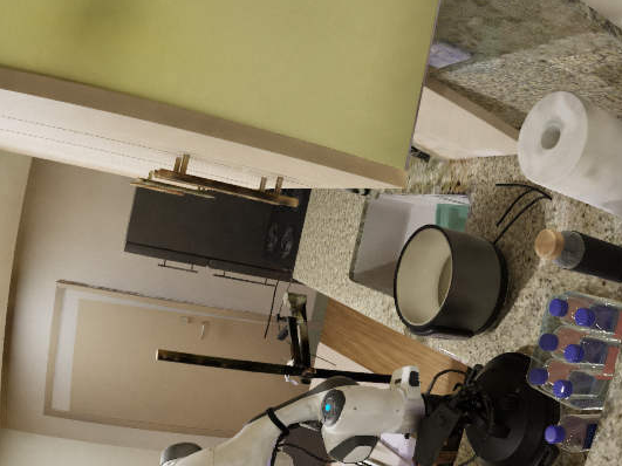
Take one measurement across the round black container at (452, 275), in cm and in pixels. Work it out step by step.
True size ≈ 25.6 cm
Edges: (437, 338), (463, 231)
Size in the image = √((463 - 437)² + (338 - 231)²) = 110 px
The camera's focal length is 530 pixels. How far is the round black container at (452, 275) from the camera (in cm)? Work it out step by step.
Distance = focal length × true size / size in the image = 530 × 25.6 / 110 = 123.3 cm
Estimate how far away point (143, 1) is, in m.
0.428
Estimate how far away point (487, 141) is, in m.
1.247
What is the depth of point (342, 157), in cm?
52.4
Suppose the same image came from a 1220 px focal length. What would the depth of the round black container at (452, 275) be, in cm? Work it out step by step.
Distance = focal length × true size / size in the image = 1220 × 25.6 / 110 = 283.9 cm
